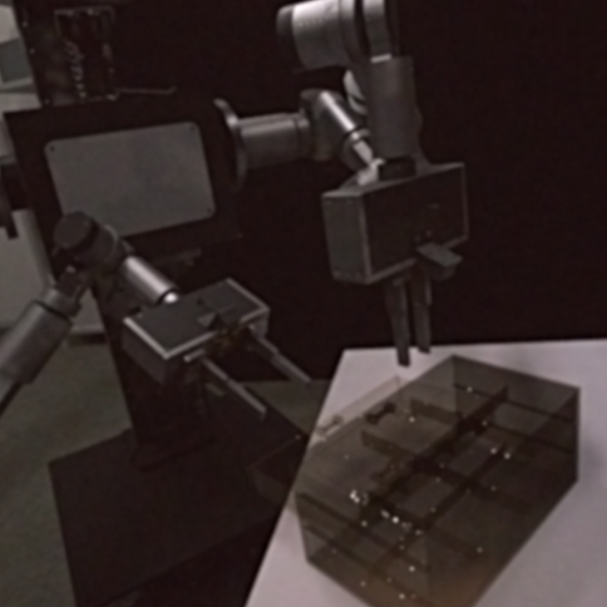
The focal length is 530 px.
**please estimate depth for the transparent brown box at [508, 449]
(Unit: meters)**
0.40 m

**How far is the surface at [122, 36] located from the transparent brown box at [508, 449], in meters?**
1.56 m

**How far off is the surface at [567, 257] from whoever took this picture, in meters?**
1.45 m

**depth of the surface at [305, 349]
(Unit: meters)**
1.79 m

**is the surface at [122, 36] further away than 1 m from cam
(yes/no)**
yes

